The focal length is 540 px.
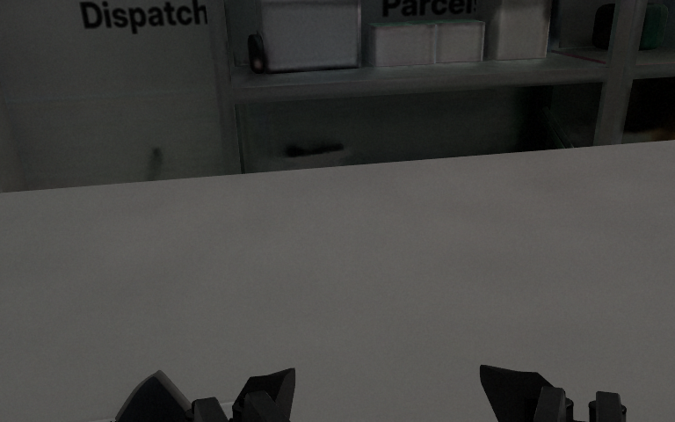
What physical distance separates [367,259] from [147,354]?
0.26 m

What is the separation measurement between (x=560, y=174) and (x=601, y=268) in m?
0.31

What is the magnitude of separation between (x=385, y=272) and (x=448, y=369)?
0.17 meters

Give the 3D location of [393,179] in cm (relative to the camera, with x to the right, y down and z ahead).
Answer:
(8.9, -5.0, 87.0)

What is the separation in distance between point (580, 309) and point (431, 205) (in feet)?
0.94

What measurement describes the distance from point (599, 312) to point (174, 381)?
39.0 cm

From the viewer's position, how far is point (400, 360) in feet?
1.51

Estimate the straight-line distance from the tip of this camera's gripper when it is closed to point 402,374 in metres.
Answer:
0.23

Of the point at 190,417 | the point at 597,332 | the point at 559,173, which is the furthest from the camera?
the point at 559,173

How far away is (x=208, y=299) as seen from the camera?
21.87 inches

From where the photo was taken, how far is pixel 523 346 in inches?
18.55

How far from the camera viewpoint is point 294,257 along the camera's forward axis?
63.5cm

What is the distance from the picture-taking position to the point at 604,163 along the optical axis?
0.92 m

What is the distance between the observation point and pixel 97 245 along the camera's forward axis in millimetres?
677

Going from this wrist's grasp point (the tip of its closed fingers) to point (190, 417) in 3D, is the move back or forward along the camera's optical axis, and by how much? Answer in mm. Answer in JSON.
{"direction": "back", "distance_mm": 76}

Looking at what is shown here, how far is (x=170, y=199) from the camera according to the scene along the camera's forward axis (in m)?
0.82

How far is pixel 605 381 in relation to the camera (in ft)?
1.40

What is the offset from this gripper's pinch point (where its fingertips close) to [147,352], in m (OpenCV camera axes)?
(-0.187, 0.059, 0.252)

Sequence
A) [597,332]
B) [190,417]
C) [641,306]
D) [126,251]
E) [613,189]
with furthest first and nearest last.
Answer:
1. [613,189]
2. [126,251]
3. [641,306]
4. [597,332]
5. [190,417]

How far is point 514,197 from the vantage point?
31.02 inches

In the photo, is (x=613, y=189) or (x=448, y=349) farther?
(x=613, y=189)

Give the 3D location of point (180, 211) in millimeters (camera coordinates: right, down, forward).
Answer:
(-223, 1, 772)

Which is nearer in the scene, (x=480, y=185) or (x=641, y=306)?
(x=641, y=306)

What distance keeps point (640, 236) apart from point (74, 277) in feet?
2.18

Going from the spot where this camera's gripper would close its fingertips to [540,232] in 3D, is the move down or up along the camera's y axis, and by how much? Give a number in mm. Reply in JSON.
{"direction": "up", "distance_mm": 38}

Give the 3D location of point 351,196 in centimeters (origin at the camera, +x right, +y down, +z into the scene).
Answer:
(2.0, -2.2, 80.8)
